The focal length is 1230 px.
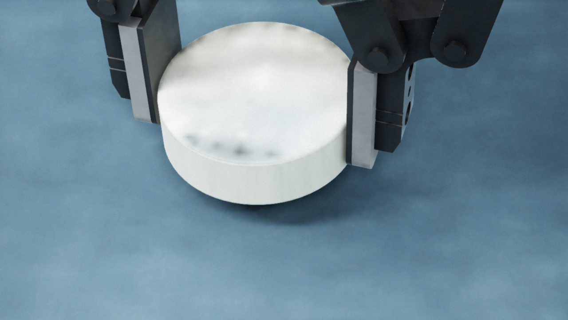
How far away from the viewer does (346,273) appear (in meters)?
0.324

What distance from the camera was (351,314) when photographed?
1.034 ft

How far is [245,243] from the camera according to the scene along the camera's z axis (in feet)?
1.086

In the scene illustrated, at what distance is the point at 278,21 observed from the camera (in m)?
0.391

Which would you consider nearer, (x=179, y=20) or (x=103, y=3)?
(x=103, y=3)

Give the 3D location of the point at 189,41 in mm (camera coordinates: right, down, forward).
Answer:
(-29, -37, 385)

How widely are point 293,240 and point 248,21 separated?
89 mm

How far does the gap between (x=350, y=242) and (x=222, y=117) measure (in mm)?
48

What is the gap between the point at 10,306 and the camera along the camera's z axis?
318 millimetres

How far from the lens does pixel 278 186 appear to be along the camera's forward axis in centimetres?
31.8

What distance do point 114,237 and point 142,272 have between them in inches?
0.57

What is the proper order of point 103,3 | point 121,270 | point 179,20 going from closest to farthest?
1. point 103,3
2. point 121,270
3. point 179,20

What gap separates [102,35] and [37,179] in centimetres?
6.1

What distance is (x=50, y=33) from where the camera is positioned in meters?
0.388

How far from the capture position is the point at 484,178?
345 millimetres

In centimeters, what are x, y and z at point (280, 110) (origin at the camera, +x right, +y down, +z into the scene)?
(-0.1, -1.3, 32.3)

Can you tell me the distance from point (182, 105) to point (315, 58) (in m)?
0.039

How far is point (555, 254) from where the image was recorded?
0.327 metres

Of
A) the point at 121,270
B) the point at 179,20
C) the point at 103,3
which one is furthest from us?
the point at 179,20

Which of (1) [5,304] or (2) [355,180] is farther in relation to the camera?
(2) [355,180]

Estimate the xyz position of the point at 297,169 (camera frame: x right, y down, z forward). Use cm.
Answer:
(0.3, 0.2, 31.5)

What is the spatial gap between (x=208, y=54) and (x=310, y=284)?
69 mm
